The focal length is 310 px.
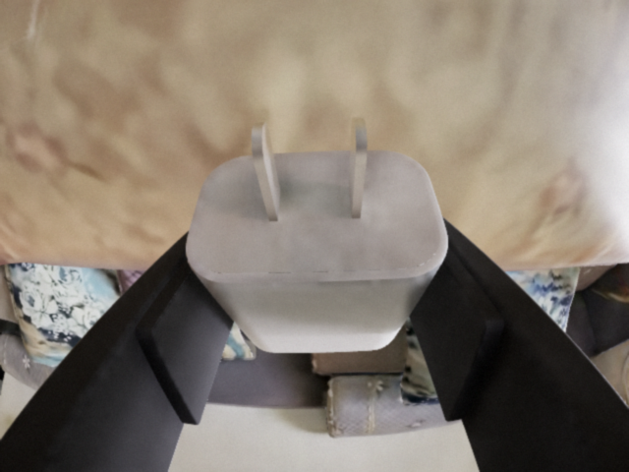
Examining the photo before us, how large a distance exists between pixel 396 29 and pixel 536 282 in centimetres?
107.2

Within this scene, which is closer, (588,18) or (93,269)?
(588,18)

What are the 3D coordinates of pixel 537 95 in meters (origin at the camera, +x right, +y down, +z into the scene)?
(0.136, -0.086, 0.141)

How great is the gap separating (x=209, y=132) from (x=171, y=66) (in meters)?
0.047

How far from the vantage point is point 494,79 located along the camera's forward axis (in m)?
0.137

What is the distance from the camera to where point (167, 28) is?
4.48 inches

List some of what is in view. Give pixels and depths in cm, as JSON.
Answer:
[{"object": "white charger", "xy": [286, 242], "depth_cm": 4.5}]

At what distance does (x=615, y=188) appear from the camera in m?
0.200

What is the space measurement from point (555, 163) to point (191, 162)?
0.877ft

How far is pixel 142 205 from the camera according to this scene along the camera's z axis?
21.7 cm

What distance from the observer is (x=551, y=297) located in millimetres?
898

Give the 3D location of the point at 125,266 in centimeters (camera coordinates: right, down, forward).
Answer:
(-20.8, 3.4, 29.5)

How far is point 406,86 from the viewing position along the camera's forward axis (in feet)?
0.480

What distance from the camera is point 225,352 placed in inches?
46.21

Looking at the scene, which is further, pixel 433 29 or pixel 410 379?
pixel 410 379

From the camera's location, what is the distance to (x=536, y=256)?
29.6 centimetres

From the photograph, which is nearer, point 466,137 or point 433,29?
point 433,29

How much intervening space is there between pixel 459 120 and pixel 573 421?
0.590ft
